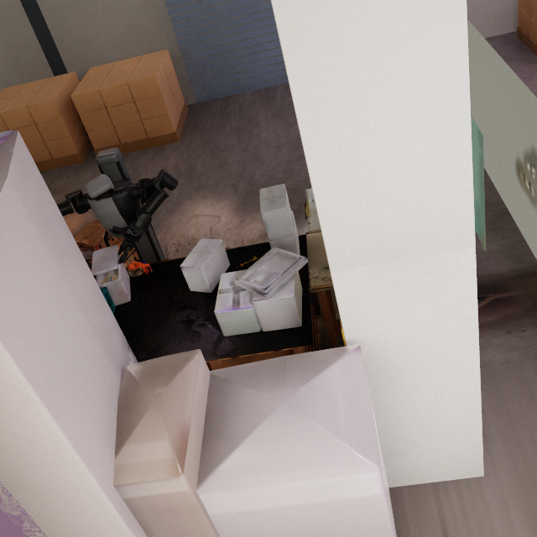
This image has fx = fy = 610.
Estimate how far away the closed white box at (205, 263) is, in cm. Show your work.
Physical size ≈ 35.4 cm
Opposite edges: (189, 288), (221, 240)
Size in the image = √((221 − 189)² + (288 − 240)²) = 58 px
Distance = focal length × physical size ÷ size in the image = 610 × 35.4 ÷ 58 = 372.3 cm
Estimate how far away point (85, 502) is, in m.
2.04
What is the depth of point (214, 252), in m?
3.65
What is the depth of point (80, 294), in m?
2.39
